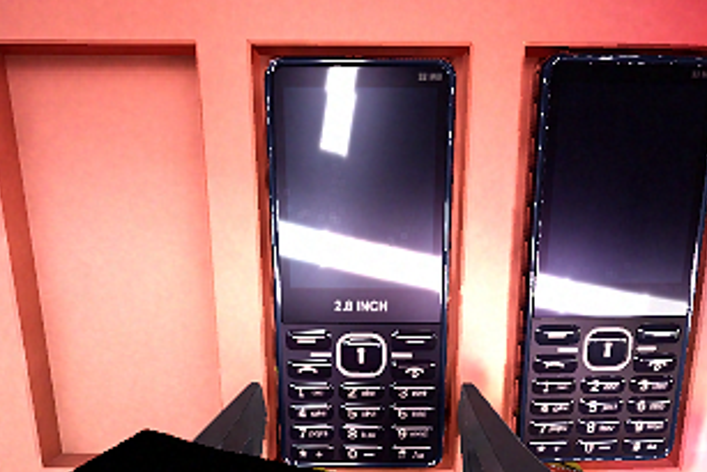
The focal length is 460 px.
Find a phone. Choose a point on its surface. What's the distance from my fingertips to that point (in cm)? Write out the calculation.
Where the fingertips would meet: at (361, 399), depth ≈ 13.3 cm
Phone: at (383, 139), depth ≈ 13.2 cm
Ahead = object depth − fingertip depth = 13.2 − 13.3 = -0.1 cm
Right of the fingertips ≈ 0.6 cm
Down from the fingertips ≈ -7.4 cm
Distance = √(ahead² + right² + down²) = √((-0.1)² + 0.6² + (-7.4)²) = 7.4 cm
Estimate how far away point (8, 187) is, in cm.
14.0
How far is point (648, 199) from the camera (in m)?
0.138
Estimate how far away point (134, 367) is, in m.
0.158
